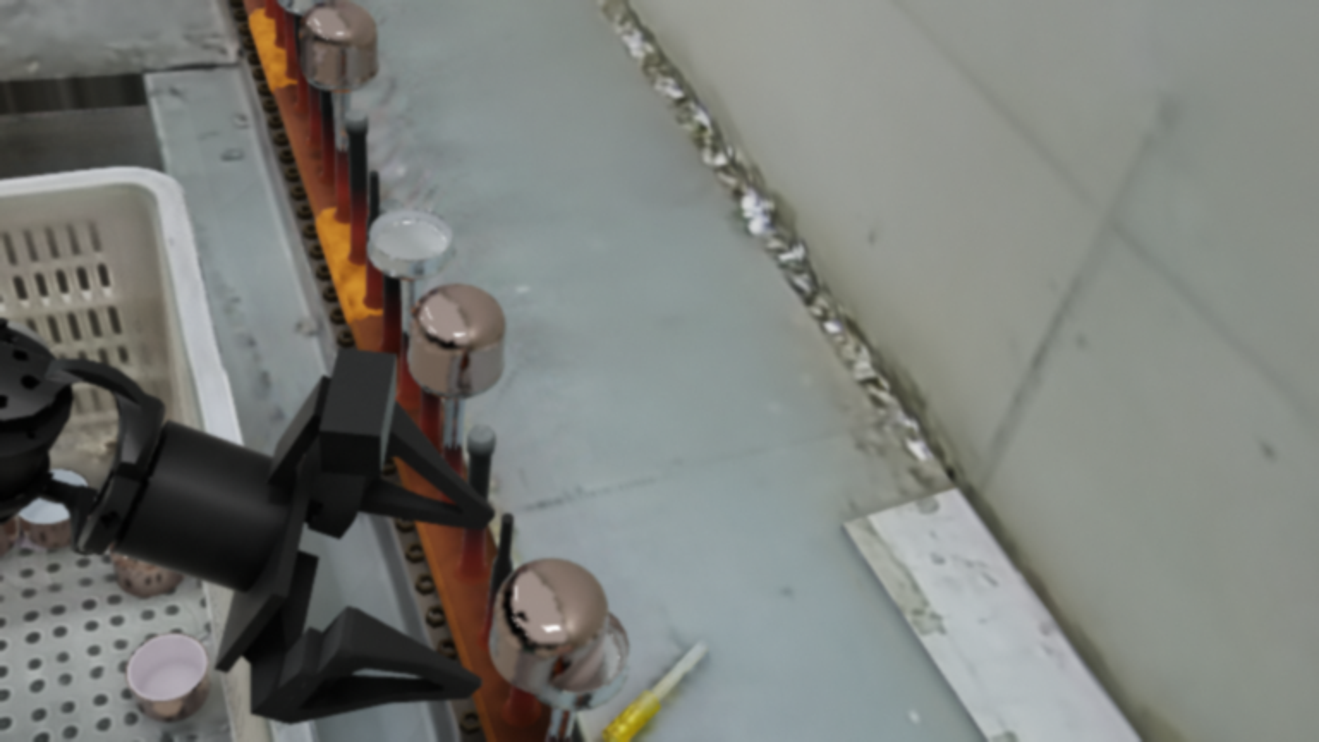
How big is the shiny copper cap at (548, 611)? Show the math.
Real span ≈ 5.6 cm
Opposite edges: (548, 558), (548, 683)
Span in the image = 683 - 558 = 125 px
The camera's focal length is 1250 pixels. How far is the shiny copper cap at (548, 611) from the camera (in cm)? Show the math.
Distance = focal length * real span / span in the image = 1250 * 5.6 / 125 = 56.0 cm
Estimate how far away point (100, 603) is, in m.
0.96
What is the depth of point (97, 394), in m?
0.96
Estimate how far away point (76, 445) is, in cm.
99.1
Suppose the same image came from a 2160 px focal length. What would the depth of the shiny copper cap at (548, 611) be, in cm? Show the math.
Distance = focal length * real span / span in the image = 2160 * 5.6 / 125 = 96.8 cm
